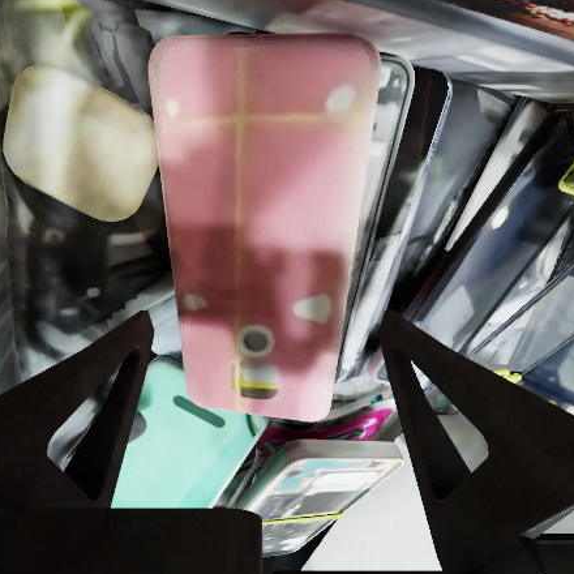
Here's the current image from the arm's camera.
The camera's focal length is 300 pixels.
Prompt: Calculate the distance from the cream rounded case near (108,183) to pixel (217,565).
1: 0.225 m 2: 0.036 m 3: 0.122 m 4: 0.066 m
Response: 3: 0.122 m

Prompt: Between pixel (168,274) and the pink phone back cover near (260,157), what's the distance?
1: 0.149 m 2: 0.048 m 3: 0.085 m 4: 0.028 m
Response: 3: 0.085 m

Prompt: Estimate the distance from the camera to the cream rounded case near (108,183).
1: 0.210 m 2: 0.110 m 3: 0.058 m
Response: 2: 0.110 m

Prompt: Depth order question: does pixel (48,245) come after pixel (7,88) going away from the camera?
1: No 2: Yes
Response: 2: Yes

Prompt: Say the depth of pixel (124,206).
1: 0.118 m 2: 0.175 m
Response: 1: 0.118 m

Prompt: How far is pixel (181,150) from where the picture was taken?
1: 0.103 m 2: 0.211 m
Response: 1: 0.103 m

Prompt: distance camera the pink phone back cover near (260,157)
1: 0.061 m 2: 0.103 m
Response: 2: 0.103 m

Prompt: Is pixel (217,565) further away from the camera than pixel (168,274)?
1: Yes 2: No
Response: 2: No

